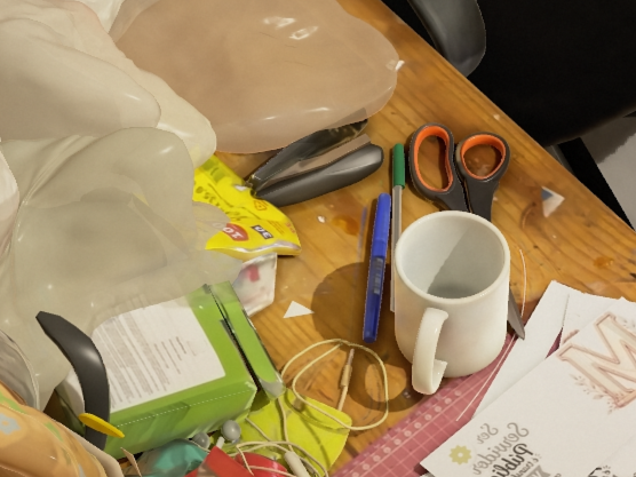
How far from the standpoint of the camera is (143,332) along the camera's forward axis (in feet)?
5.022

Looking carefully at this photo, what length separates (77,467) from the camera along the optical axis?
1270mm

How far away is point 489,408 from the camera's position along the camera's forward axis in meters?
1.533

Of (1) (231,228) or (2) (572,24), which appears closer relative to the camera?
(1) (231,228)

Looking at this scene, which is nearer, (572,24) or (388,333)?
(388,333)

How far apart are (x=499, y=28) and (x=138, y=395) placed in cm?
75.7

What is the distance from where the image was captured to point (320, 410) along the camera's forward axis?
60.15 inches

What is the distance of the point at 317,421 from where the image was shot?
1542 millimetres

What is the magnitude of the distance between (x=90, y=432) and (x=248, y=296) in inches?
8.44

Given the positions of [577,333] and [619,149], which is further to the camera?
[619,149]

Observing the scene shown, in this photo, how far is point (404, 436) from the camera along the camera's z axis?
1.532 metres

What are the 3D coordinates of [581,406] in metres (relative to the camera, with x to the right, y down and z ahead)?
(0.191, 0.122, 1.532)

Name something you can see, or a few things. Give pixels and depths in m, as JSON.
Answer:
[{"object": "plain white mug", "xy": [434, 252], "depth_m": 1.565}, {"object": "white printed sheet", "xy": [502, 452], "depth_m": 1.510}]

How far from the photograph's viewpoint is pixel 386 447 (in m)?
1.527

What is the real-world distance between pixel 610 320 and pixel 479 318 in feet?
0.409

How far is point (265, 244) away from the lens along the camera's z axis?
1.606m

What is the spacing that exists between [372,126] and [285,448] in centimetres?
31.6

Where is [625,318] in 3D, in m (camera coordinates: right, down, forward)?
(0.229, 0.060, 1.579)
